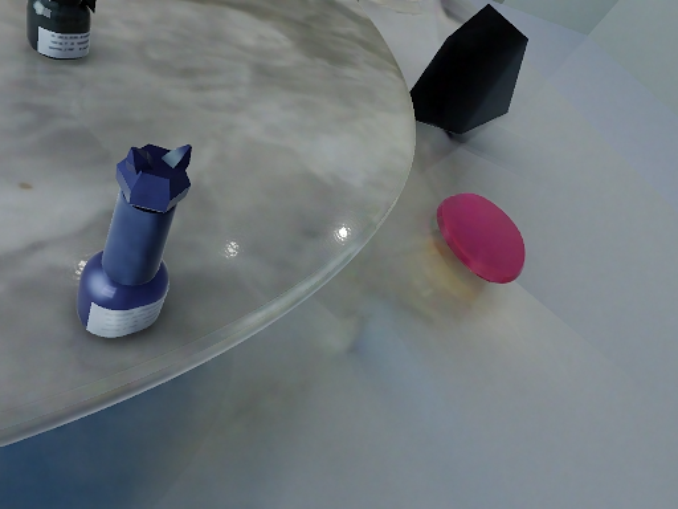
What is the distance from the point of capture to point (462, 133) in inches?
53.32

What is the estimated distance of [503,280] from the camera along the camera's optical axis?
81.1 centimetres

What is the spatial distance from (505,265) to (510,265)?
15 mm

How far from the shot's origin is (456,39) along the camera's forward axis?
1.257 metres

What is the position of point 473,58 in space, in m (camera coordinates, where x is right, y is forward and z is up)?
(0.364, 1.264, 0.529)

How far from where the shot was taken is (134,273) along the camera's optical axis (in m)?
0.172

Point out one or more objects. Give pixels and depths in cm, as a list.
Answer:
- pink stool (478, 248): 82.9 cm
- blue small bottle (141, 306): 18.5 cm
- black seat (485, 92): 131.3 cm
- black small bottle (50, 29): 26.7 cm

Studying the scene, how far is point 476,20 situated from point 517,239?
2.396 feet

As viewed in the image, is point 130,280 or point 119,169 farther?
point 130,280

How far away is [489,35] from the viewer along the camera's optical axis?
4.197ft

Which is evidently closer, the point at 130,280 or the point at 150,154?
the point at 150,154

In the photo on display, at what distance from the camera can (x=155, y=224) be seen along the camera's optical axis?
0.512 ft

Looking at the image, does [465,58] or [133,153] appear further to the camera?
[465,58]

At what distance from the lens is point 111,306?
178 mm

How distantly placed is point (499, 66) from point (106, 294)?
1351 millimetres

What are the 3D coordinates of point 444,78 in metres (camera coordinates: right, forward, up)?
(0.282, 1.249, 0.470)

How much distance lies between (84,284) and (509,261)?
0.786 meters

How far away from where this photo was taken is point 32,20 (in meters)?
0.266
